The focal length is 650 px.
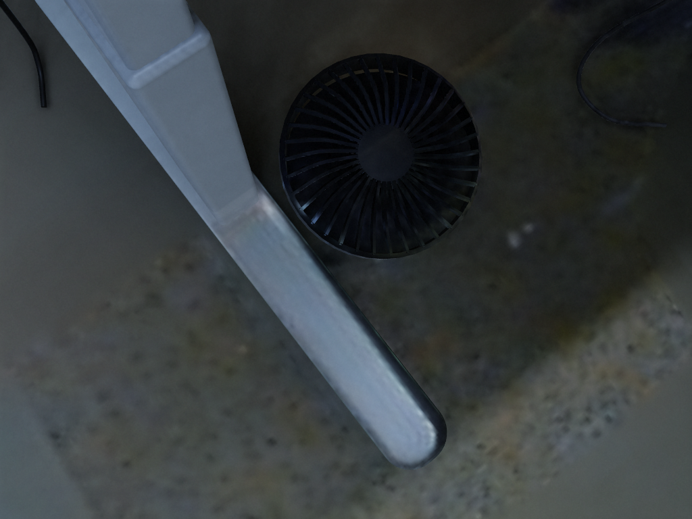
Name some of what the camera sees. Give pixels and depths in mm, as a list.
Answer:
- floor fan (389, 140): 636 mm

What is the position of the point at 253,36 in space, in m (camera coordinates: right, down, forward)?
(-0.106, -0.255, 0.738)

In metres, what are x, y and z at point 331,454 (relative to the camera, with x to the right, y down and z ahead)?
(-0.015, 0.205, 0.677)

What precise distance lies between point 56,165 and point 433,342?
0.45m

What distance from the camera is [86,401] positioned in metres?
0.67

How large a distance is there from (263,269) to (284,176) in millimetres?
101

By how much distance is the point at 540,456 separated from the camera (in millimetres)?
690

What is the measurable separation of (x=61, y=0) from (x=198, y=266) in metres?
0.32

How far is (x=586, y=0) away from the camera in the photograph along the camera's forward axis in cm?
77.0

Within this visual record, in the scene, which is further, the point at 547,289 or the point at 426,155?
the point at 547,289

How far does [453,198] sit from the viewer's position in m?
0.67

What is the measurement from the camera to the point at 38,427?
663mm

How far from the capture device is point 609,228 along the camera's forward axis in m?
0.73

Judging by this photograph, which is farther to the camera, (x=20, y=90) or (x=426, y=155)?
(x=20, y=90)

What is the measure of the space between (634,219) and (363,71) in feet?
1.16

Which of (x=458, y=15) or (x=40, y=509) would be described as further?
(x=458, y=15)

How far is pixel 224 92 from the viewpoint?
39.1 centimetres

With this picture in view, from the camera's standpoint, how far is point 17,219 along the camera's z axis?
27.23 inches
